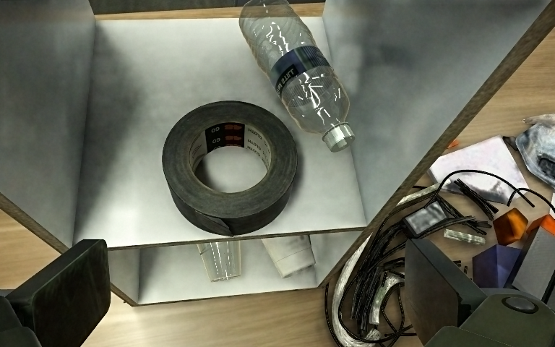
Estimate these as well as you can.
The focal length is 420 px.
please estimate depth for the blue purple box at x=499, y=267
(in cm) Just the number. 66.7
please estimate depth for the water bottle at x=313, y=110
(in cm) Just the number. 42.3
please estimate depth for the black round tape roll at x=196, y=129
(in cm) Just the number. 40.7
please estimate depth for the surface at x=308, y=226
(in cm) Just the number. 42.4
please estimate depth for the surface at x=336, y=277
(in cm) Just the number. 72.1
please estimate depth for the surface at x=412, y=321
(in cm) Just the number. 11.4
